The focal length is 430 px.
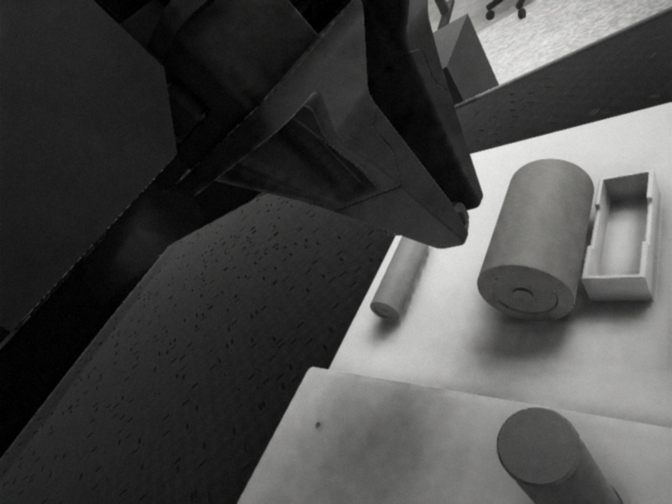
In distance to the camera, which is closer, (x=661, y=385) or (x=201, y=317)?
(x=661, y=385)

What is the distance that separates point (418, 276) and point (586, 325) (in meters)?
0.085

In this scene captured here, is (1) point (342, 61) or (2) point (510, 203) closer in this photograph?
(1) point (342, 61)

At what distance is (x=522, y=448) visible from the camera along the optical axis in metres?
0.087

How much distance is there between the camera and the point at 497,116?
11.85 inches

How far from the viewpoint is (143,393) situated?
32.3cm

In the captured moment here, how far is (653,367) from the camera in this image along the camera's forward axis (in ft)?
0.421

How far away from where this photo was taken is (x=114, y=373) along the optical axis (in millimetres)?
383

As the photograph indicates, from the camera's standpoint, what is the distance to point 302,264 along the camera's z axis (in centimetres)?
31.9

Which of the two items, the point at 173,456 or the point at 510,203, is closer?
the point at 510,203

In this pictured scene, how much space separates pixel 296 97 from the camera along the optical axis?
6.8cm

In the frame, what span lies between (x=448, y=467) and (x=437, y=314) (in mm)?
75

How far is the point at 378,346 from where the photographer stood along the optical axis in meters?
0.202

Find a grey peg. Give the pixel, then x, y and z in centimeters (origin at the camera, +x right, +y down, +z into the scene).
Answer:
[567, 472], at (4.3, 4.1, 7.9)

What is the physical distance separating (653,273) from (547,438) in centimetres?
9.5

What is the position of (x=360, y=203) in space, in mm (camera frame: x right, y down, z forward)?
(7, -13, 116)

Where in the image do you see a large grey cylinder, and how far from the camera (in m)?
[545, 289], 0.147 m

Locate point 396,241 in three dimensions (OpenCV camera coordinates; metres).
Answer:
(0.036, -0.006, 0.253)

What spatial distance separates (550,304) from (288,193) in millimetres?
101
